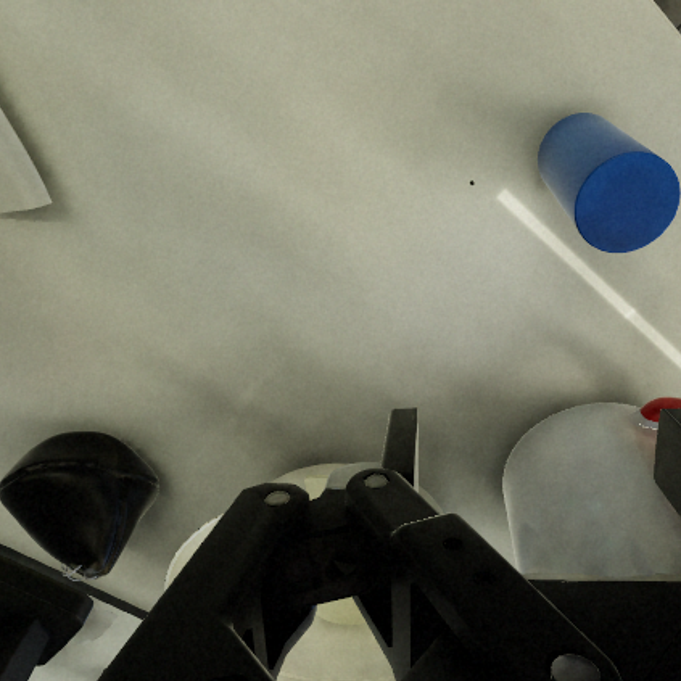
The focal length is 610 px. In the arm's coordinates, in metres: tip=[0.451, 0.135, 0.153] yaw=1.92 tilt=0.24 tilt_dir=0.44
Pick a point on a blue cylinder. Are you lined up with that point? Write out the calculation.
Blue cylinder: at (596, 168)
Spot straight below the gripper: (493, 283)
Error right in the image ≈ 0.018 m
Error up in the image ≈ 0.062 m
Image right, in the arm's axes = (cos(yaw), sin(yaw)) = (cos(1.92), sin(1.92)) = (-0.342, 0.940)
Image up, in the arm's axes = (-sin(yaw), cos(yaw)) = (-0.940, -0.342)
Move = error right × image right + error up × image up = 0.018 × (-0.342, 0.940) + 0.062 × (-0.940, -0.342) = (-0.064, -0.004) m
New position = tip + move = (0.451, 0.135) + (-0.064, -0.004) = (0.387, 0.131) m
Length of the move = √((-0.064)² + (-0.004)²) = 0.064 m
Lined up (within 0.02 m)? 0.064 ≥ 0.02, so no
